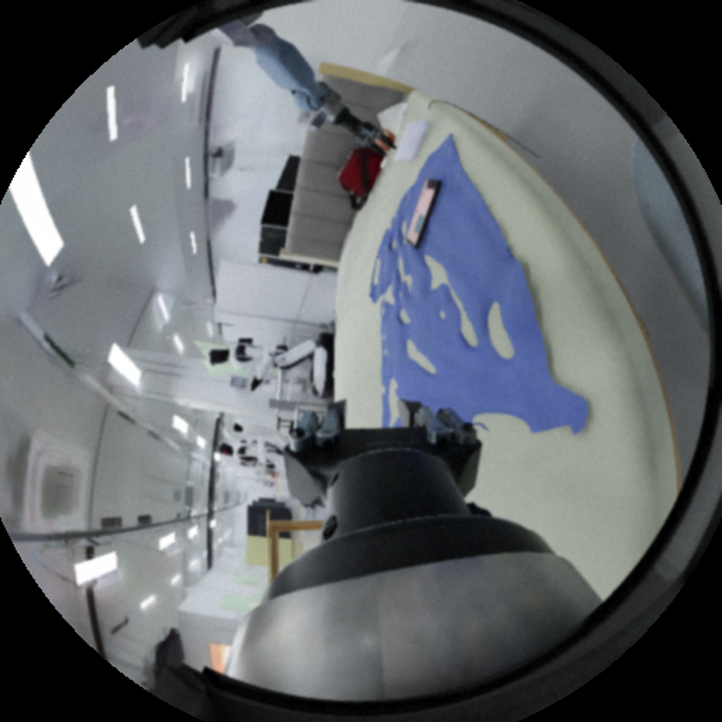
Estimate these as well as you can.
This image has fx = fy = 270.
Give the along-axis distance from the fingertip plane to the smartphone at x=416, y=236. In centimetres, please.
33.8
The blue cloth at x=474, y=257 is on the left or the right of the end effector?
right
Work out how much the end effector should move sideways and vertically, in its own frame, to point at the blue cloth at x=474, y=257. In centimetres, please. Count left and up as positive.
[-16.2, 17.1]
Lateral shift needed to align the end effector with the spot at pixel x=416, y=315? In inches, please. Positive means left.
-4.2
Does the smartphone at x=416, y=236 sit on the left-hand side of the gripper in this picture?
no
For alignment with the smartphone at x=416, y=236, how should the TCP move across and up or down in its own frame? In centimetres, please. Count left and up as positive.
[-11.6, 26.2]
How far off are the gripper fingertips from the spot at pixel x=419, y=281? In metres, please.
0.369
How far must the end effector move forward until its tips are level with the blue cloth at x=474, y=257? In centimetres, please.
14.8
